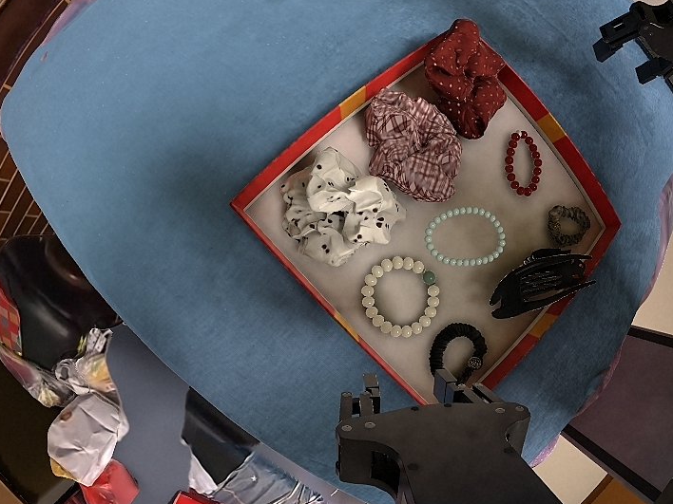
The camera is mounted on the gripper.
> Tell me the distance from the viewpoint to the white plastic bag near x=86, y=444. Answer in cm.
43 cm
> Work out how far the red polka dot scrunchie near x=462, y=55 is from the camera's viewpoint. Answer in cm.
20 cm
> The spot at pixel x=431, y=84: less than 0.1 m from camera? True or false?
False
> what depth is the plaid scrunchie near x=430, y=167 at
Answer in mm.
227 mm
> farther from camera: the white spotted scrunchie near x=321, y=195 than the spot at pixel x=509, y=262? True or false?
False
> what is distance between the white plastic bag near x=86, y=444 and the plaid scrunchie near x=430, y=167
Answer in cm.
79 cm
